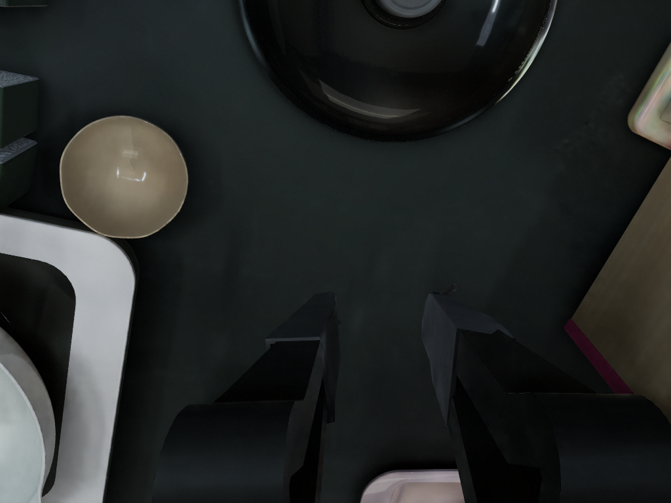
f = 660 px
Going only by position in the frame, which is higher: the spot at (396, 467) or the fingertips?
In the frame, the fingertips appear higher than the spot at (396, 467).

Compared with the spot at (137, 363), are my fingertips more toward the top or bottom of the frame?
The fingertips are nearer the top of the frame than the spot at (137, 363).

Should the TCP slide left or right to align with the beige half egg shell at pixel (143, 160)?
Confirmed: left.

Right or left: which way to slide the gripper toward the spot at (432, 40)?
I'm going with right.

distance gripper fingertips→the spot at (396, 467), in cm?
Distance is 18.6cm.

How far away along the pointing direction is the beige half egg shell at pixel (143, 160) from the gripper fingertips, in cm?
About 11.0cm along the axis.

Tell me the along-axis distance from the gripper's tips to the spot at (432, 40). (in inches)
Still 4.3in.

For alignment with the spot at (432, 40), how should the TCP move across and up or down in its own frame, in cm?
Shift 2.4cm to the right and 4.9cm up.

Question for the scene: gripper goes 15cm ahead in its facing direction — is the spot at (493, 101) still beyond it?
nope

